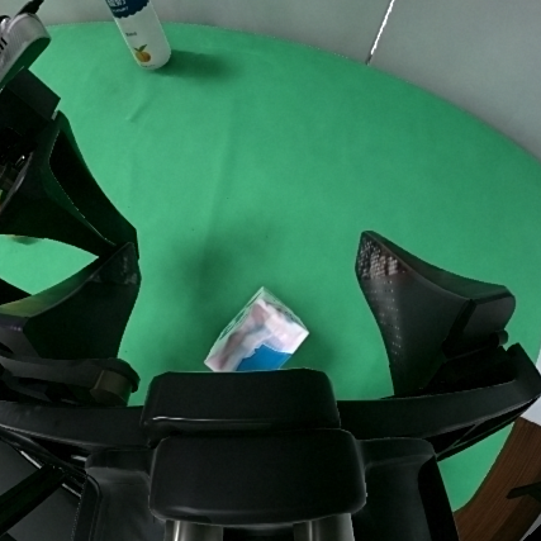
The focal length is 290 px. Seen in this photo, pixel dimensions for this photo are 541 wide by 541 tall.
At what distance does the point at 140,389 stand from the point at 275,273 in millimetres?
198

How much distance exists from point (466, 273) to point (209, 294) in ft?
0.983

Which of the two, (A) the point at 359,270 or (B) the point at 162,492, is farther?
(A) the point at 359,270

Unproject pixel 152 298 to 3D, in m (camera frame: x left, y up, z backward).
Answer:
(0.122, -0.032, -0.282)

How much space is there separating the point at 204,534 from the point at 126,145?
0.361m

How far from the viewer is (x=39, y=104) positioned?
0.054m

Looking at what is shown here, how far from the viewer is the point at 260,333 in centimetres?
18.0

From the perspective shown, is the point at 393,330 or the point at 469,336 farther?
the point at 393,330

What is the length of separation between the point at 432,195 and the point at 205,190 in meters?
0.263

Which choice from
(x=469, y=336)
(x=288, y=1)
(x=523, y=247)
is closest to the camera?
(x=469, y=336)

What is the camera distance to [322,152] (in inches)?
11.56

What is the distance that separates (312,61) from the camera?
0.984 ft

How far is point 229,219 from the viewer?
288 millimetres

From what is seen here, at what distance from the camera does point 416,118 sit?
0.300m

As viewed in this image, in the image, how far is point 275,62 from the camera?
0.978 ft

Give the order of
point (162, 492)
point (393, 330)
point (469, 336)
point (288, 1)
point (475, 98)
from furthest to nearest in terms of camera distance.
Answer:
point (475, 98)
point (288, 1)
point (393, 330)
point (469, 336)
point (162, 492)

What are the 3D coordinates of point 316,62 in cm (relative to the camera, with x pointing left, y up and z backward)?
(-6.6, 26.7, -30.0)

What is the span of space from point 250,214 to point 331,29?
26.3cm

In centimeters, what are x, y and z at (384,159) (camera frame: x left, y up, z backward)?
(-13.5, 12.4, -29.6)

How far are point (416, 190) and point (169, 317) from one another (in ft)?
1.010

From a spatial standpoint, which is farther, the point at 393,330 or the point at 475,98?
the point at 475,98

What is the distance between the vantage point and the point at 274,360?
0.180 metres

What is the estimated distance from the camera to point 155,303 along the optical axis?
0.281 m
